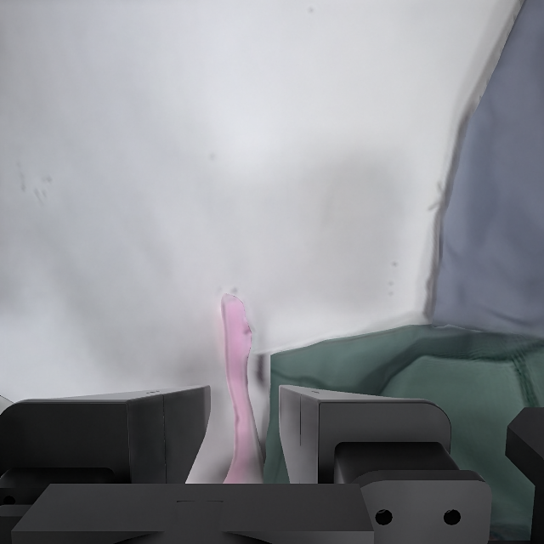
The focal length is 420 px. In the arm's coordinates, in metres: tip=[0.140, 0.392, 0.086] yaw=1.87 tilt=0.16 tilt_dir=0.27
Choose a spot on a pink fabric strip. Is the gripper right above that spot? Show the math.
Pink fabric strip: pixel (239, 340)
Where the gripper would land: (249, 358)
Error right in the picture: about -0.003 m
Error up in the picture: about 0.009 m
Picture right, in the arm's axes = (cos(yaw), sin(yaw)) = (cos(1.87), sin(1.87)) = (-0.295, 0.956)
Picture up, in the arm's axes = (-sin(yaw), cos(yaw)) = (-0.956, -0.295)
Move = error right * picture right + error up * picture up = -0.003 * (-0.295, 0.956) + 0.009 * (-0.956, -0.295) = (-0.008, -0.006) m
Target = tip + move = (0.140, 0.392) + (-0.008, -0.006) = (0.132, 0.386) m
Length of the move = sqrt((-0.008)^2 + (-0.006)^2) = 0.010 m
Lined up (within 0.02 m)? 0.010 < 0.02, so yes
